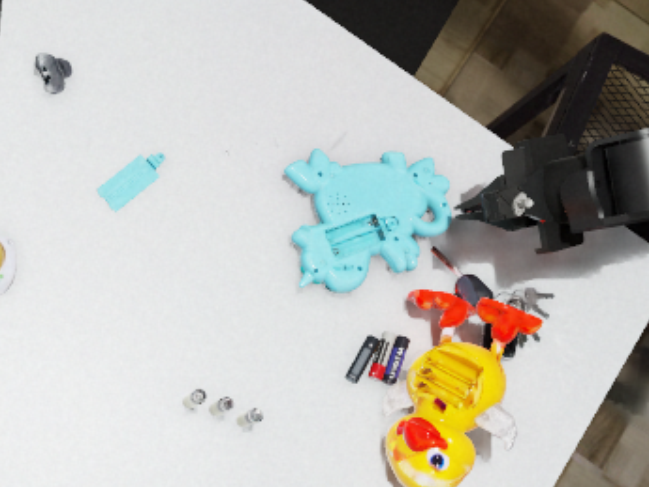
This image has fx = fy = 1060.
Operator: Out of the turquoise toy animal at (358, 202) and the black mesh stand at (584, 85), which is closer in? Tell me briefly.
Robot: That would be the turquoise toy animal.
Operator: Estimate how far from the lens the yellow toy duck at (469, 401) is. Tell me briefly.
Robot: 1.018 meters from the camera.
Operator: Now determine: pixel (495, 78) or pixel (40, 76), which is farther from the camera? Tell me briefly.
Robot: pixel (495, 78)
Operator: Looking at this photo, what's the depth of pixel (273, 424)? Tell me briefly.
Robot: Its depth is about 1.036 meters.
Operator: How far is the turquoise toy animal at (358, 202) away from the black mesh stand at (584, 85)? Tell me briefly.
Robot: ~0.615 meters
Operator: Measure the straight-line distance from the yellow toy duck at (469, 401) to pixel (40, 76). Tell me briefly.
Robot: I'd say 0.521 meters.
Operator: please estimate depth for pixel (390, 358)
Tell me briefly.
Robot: Looks like 1.081 meters.
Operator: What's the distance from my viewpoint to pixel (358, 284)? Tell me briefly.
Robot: 1.076 meters or so.
